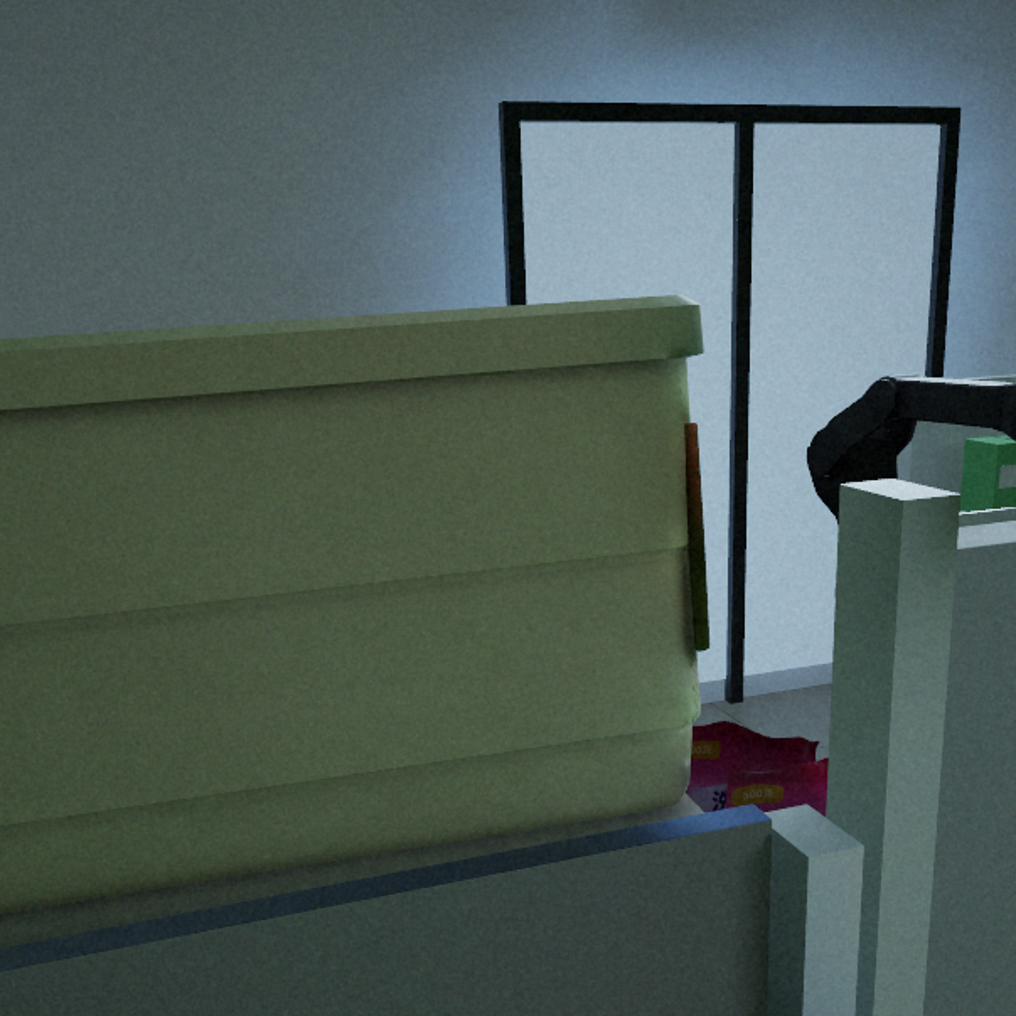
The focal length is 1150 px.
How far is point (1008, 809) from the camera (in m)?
0.586
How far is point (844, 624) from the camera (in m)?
0.559
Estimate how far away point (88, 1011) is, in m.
0.479
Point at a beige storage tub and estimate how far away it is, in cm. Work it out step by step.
Position in the image: (164, 664)
Endpoints: (182, 327), (219, 879)
Size in the image = √((219 - 182)² + (879 - 327)²) = 553 px
Physical size ≈ 26.4 cm
Depth = focal length × physical size / size in the image = 1150 × 26.4 / 553 = 54.9 cm
